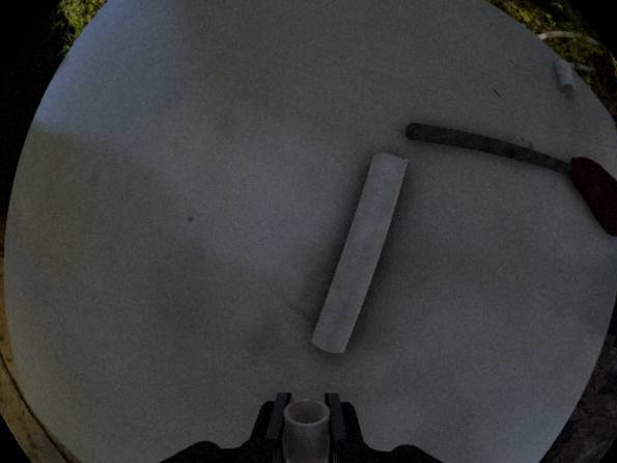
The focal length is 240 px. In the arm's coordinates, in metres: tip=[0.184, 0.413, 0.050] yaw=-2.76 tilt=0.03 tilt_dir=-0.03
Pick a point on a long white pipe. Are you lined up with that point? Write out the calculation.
Long white pipe: at (388, 167)
Where the gripper would land: (311, 377)
Offset right in the picture ≈ 0.041 m
Offset up in the picture ≈ 0.124 m
Picture right, in the arm's axes = (cos(yaw), sin(yaw)) = (cos(-2.76), sin(-2.76)) = (-0.928, -0.372)
Picture up, in the arm's axes = (-sin(yaw), cos(yaw)) = (0.372, -0.928)
Move = offset right * picture right + offset up * picture up = 0.041 * (-0.928, -0.372) + 0.124 * (0.372, -0.928) = (0.008, -0.130) m
Target = tip + move = (0.184, 0.413) + (0.008, -0.130) = (0.192, 0.283) m
Length of the move = sqrt(0.008^2 + (-0.130)^2) = 0.130 m
Lined up (within 0.02 m)? 0.130 >= 0.02, so no
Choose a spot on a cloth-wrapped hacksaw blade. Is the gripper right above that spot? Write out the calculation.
Cloth-wrapped hacksaw blade: at (578, 167)
Where the gripper would land: (311, 377)
Offset right in the picture ≈ 0.240 m
Offset up in the picture ≈ 0.155 m
Picture right, in the arm's axes = (cos(yaw), sin(yaw)) = (cos(-2.76), sin(-2.76)) = (-0.928, -0.372)
Picture up, in the arm's axes = (-sin(yaw), cos(yaw)) = (0.372, -0.928)
Move = offset right * picture right + offset up * picture up = 0.240 * (-0.928, -0.372) + 0.155 * (0.372, -0.928) = (-0.165, -0.233) m
Target = tip + move = (0.184, 0.413) + (-0.165, -0.233) = (0.019, 0.180) m
Length of the move = sqrt((-0.165)^2 + (-0.233)^2) = 0.286 m
Lined up (within 0.02 m)? 0.286 >= 0.02, so no
